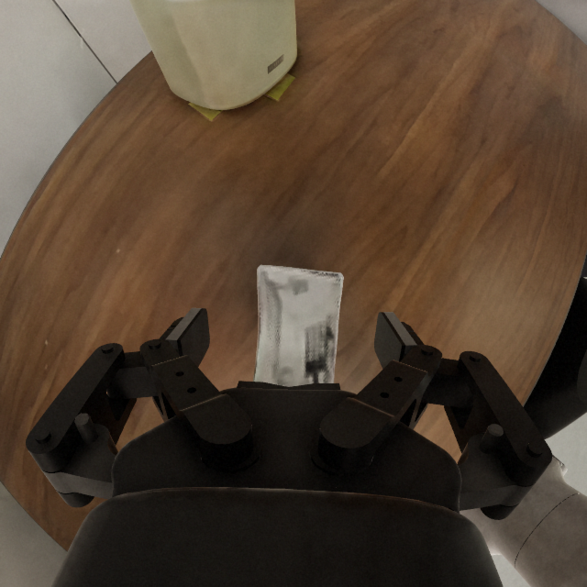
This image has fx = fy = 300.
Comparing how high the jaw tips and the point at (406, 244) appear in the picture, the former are lower.
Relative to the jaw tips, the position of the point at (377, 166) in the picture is higher.
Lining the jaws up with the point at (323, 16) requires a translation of 0.035m right and 0.306m up.
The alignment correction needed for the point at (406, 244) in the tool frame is 0.097m right and 0.025m up.
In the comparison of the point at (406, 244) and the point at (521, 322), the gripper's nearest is the point at (406, 244).
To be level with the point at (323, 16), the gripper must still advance 0.219m.
